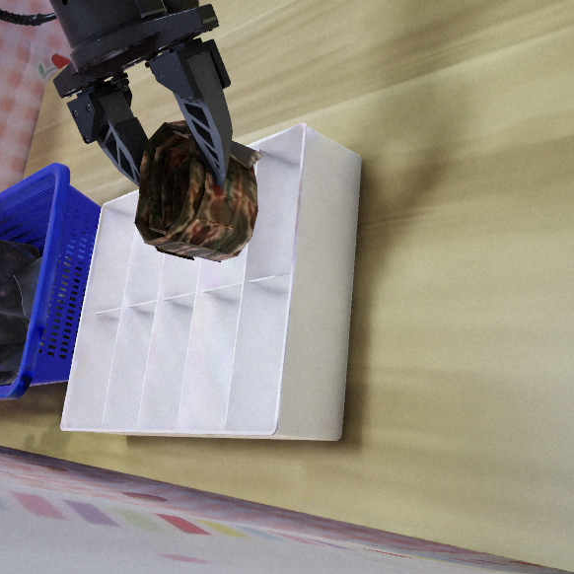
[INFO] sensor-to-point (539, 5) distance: 54cm.
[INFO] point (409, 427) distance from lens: 53cm.
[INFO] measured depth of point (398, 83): 63cm.
